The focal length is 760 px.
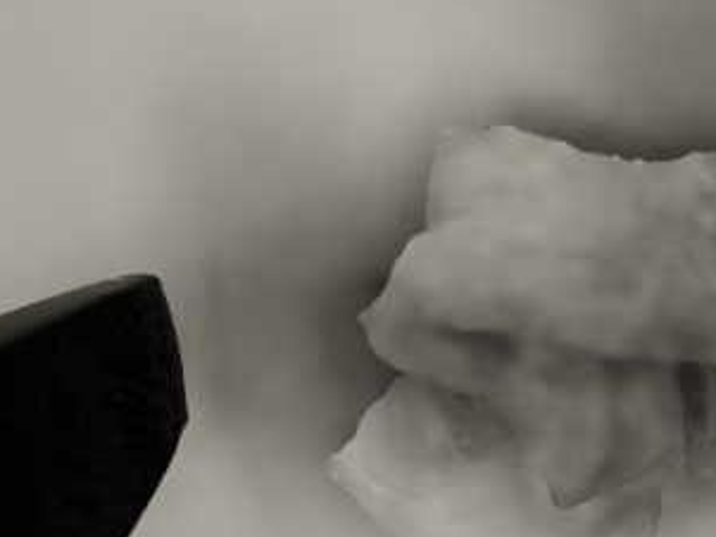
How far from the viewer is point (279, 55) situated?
9.8cm

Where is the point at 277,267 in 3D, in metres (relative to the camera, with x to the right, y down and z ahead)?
(-0.010, 0.000, 0.109)

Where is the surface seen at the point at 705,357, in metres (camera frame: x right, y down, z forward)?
(0.041, 0.011, 0.084)

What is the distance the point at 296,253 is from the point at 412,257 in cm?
1.9

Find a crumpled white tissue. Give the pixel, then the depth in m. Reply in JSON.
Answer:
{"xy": [536, 319], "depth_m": 0.090}

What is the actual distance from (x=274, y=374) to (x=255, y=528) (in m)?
0.029

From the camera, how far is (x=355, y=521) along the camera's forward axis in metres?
0.125

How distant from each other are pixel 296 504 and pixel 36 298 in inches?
1.90

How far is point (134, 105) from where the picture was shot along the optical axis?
0.340 ft

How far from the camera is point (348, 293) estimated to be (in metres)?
0.109

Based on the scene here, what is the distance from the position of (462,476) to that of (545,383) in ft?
0.066

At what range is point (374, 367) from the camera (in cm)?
11.3

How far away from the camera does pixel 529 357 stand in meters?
0.094

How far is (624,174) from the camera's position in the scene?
75 mm

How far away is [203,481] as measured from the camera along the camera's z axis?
0.126 m
